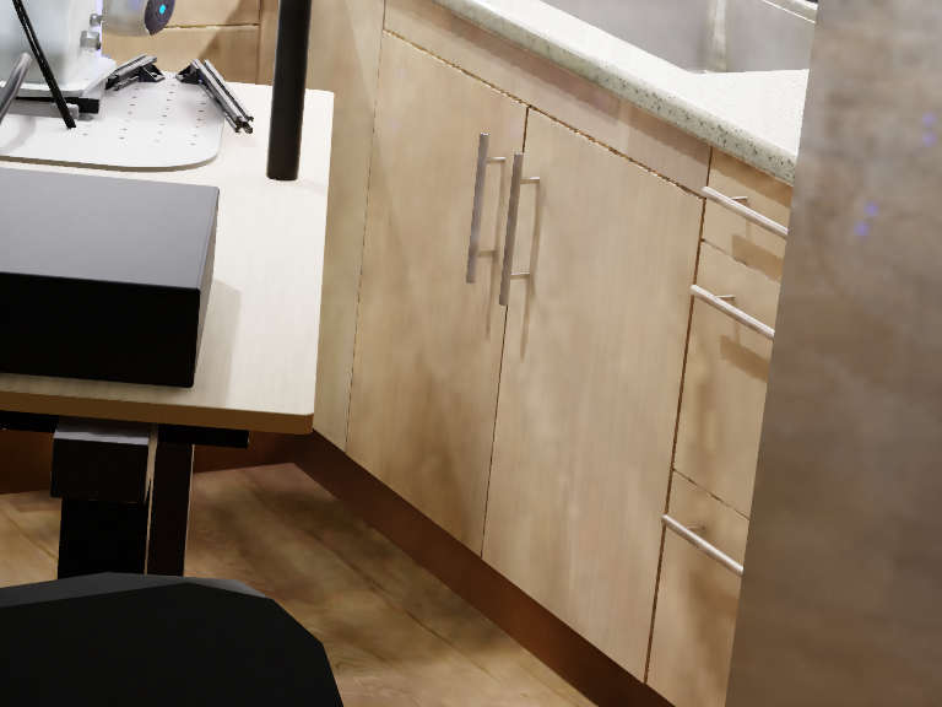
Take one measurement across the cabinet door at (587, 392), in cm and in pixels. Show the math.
Real span ≈ 63.6 cm
Endpoints: (562, 621), (614, 149)
Span in pixels = √((614 - 562)² + (621 - 149)²) = 475 px
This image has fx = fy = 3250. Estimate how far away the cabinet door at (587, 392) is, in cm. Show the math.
Distance = focal length · real span / span in pixels = 3250 · 63.6 / 475 = 435.2 cm
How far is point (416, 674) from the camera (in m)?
4.312
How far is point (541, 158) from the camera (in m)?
4.208
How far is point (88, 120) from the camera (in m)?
3.625
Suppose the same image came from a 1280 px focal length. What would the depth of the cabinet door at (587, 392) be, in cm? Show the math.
Distance = focal length · real span / span in pixels = 1280 · 63.6 / 475 = 171.4 cm
